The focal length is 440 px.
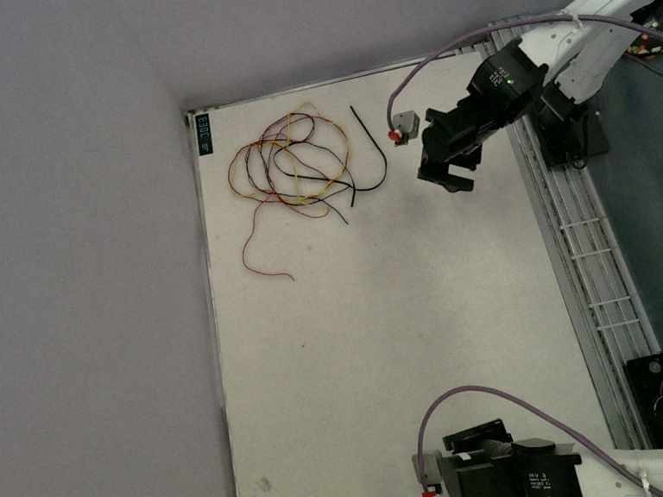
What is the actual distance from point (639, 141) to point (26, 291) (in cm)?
113.0

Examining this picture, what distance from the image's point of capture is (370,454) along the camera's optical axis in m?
0.841

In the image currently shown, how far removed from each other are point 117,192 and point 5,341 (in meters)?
0.331

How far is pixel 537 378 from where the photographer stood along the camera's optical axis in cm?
85.2

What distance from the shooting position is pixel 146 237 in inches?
29.28

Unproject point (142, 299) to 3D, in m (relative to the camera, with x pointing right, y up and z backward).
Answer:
(-0.290, -0.079, -0.677)

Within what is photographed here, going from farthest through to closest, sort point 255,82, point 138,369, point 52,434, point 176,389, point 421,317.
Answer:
point 255,82 > point 421,317 > point 176,389 > point 138,369 > point 52,434

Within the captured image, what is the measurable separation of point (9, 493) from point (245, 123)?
2.794 feet

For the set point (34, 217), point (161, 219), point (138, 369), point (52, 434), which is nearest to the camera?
point (52, 434)

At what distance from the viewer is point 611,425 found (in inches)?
32.89

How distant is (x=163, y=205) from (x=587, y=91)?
0.809m

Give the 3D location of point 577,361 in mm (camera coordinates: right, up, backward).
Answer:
(475, -219, -853)

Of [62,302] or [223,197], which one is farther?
[223,197]

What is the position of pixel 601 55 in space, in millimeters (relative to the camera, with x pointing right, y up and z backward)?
(434, 310, -711)

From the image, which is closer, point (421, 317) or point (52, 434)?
point (52, 434)

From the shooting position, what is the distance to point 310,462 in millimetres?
846

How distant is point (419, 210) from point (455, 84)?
1.062 ft

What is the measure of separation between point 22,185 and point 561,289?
0.923m

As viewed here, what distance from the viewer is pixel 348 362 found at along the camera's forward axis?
34.99 inches

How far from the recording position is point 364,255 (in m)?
0.943

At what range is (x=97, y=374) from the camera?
0.520 metres

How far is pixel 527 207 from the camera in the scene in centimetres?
94.1

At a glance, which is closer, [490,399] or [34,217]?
[34,217]
